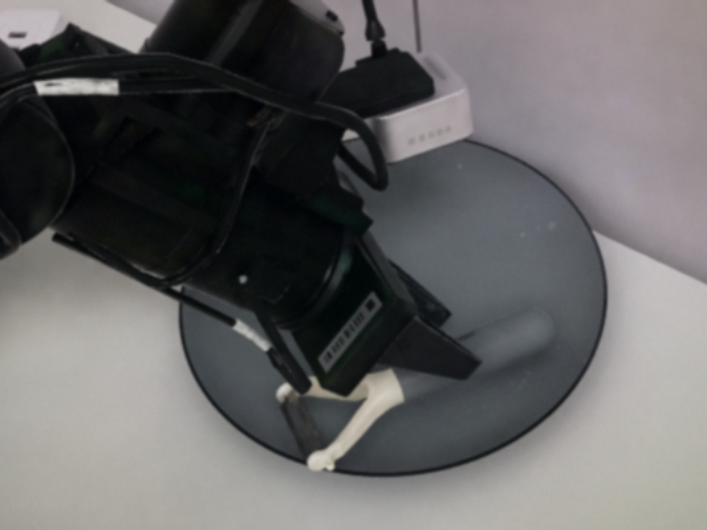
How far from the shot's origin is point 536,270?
0.545m

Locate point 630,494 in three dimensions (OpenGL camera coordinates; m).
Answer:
(0.129, -0.107, -0.470)

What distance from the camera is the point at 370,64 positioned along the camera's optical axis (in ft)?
1.345

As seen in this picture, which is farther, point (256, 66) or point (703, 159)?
point (703, 159)

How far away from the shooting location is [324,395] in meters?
0.504

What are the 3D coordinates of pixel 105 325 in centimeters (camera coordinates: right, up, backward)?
(-14.0, -3.4, -56.7)

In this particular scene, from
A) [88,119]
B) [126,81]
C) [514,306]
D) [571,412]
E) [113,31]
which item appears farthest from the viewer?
[113,31]

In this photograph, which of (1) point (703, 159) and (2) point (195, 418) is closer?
(1) point (703, 159)

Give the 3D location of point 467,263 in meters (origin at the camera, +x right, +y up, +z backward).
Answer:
(0.063, 0.001, -0.557)

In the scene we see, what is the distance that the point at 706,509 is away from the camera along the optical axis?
1.514 ft

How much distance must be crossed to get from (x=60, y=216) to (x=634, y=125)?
0.285 meters

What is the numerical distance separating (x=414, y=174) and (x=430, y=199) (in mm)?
20

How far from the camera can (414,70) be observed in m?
0.399

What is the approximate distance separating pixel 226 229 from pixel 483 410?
0.608 feet

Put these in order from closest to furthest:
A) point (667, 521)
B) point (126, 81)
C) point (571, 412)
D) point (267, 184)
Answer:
point (126, 81), point (267, 184), point (667, 521), point (571, 412)

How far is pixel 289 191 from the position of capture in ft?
1.313

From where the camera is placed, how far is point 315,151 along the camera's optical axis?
0.394m

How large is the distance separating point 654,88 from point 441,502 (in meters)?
0.220

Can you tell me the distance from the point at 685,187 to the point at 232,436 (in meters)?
0.261

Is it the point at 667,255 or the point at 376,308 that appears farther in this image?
the point at 667,255

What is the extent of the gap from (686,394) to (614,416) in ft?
0.125

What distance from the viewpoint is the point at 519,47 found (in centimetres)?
51.3

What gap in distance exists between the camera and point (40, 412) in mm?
535
